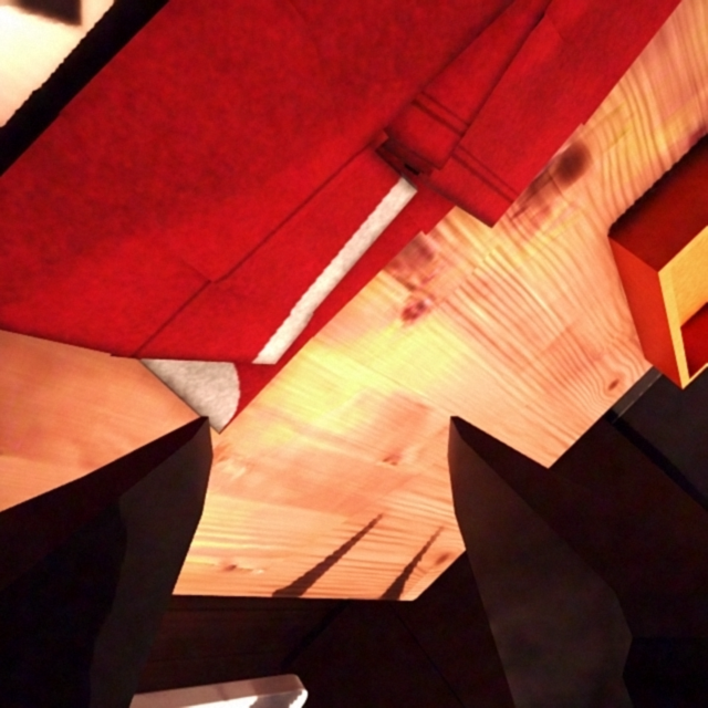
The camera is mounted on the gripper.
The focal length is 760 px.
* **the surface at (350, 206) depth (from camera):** 0.28 m
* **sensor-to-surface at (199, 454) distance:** 0.15 m
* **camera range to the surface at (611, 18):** 0.30 m
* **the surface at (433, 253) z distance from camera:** 0.36 m
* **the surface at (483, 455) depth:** 0.13 m
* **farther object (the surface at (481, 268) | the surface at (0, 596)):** the surface at (481, 268)
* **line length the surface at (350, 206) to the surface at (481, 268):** 0.13 m
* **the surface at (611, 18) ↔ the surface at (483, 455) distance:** 0.24 m
